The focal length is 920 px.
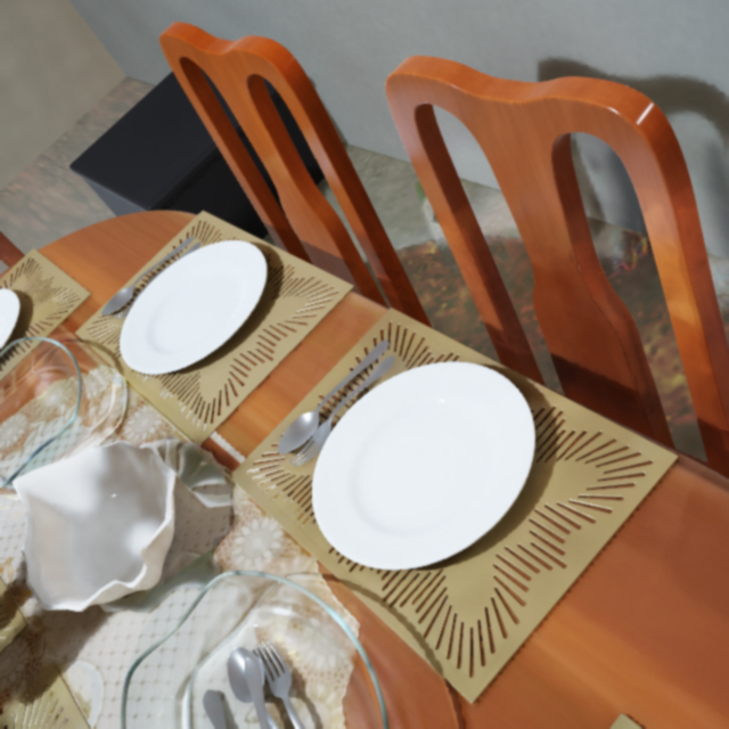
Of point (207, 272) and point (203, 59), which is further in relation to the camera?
point (207, 272)

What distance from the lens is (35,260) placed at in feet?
5.796

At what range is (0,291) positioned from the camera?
1.702 m

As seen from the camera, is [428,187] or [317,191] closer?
[428,187]

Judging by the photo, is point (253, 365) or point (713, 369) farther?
point (253, 365)

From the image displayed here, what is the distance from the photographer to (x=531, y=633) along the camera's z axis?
0.830 metres

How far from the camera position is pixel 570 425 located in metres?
0.952

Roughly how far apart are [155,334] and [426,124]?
1.955 feet

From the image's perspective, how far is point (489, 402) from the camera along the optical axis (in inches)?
39.42

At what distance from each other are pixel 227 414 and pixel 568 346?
451 mm

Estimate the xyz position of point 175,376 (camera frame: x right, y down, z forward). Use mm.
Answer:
(-272, 17, 1323)

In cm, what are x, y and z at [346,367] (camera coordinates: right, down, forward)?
(-2.2, 0.4, 116.7)

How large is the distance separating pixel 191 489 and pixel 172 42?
650 mm

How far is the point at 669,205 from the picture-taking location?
2.586 feet

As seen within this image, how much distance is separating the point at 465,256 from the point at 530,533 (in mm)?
387

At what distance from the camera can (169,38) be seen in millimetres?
1328

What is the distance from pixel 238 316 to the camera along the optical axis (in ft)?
4.314
